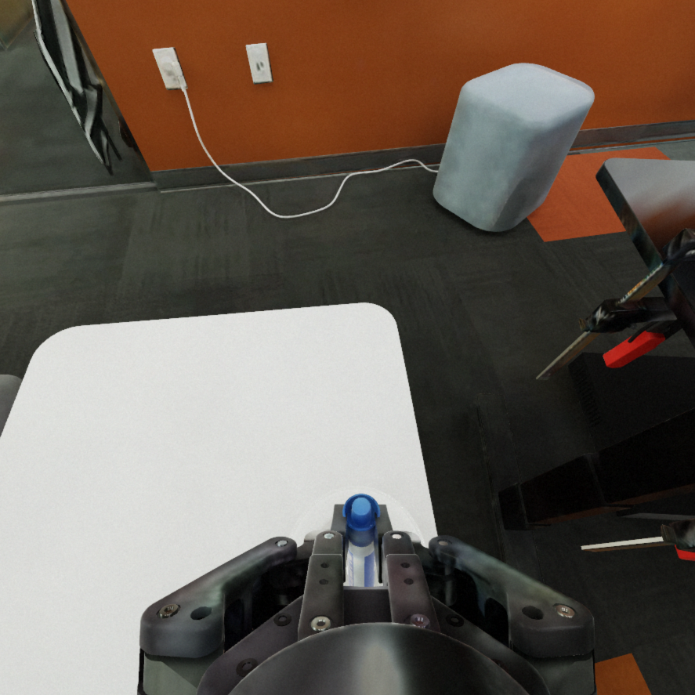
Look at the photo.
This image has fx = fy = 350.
In this photo, does the blue-grey pouf at (483,160) lie less than 60 centimetres from the point the shot was taken from? no
Tell me the distance between the blue-grey pouf at (483,160) and the point at (477,128). [cm] 10
Given 300 centimetres, is the point at (477,128) nearer the camera than that? yes
